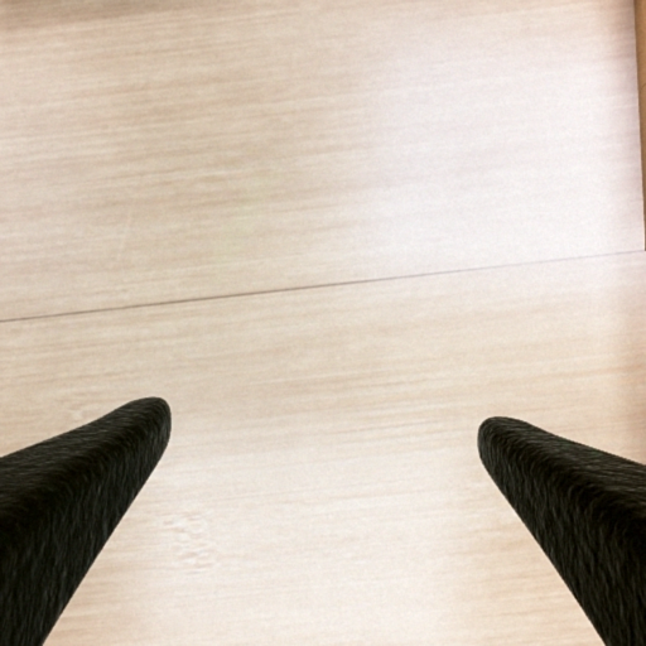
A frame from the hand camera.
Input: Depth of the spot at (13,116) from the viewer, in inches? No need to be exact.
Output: 8 in.
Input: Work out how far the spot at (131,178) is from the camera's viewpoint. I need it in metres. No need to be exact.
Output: 0.21 m.
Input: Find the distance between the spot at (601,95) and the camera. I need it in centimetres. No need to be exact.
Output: 21 cm.
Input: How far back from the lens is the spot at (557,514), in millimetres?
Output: 88 mm.
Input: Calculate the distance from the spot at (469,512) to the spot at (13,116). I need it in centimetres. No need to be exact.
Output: 19 cm.
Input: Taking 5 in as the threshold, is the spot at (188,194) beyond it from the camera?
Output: Yes.
